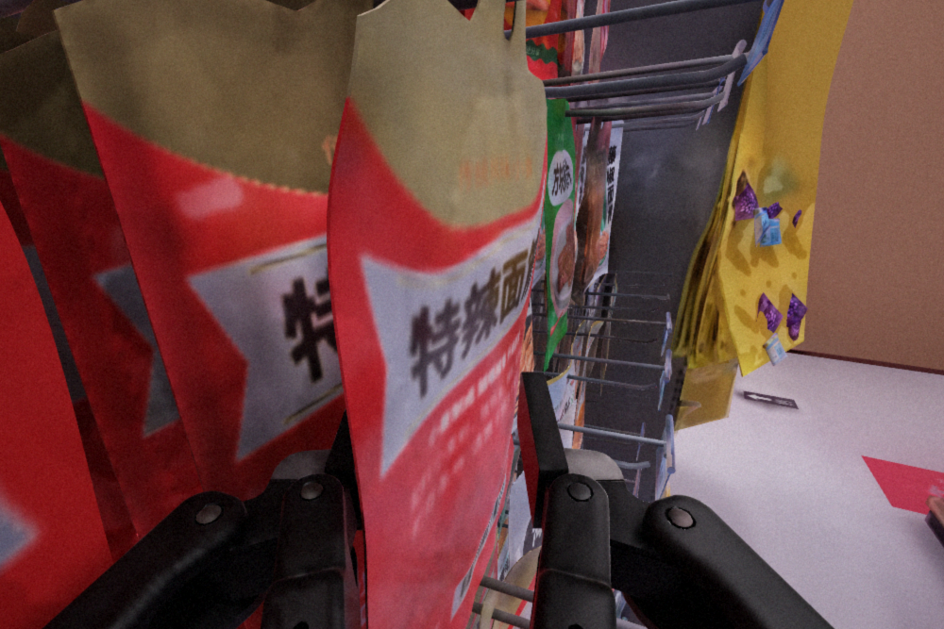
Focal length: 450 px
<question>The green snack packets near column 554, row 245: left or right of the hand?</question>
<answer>right</answer>
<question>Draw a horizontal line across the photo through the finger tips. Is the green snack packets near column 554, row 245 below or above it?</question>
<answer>above</answer>
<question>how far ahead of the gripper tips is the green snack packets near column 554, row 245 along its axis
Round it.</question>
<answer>about 31 centimetres</answer>
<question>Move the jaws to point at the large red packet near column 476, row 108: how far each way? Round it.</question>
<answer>1 centimetre right; 8 centimetres up</answer>
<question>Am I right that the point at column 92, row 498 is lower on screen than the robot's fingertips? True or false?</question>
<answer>true</answer>
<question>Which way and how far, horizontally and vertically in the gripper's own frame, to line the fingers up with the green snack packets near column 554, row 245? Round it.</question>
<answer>9 centimetres right / 6 centimetres down</answer>
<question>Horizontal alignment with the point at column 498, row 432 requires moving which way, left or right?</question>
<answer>right</answer>
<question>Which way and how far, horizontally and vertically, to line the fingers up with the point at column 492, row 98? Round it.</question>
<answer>1 centimetre right; 8 centimetres up</answer>
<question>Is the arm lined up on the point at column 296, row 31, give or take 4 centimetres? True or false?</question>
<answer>false</answer>
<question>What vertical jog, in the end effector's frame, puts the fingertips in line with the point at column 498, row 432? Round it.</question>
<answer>4 centimetres down</answer>
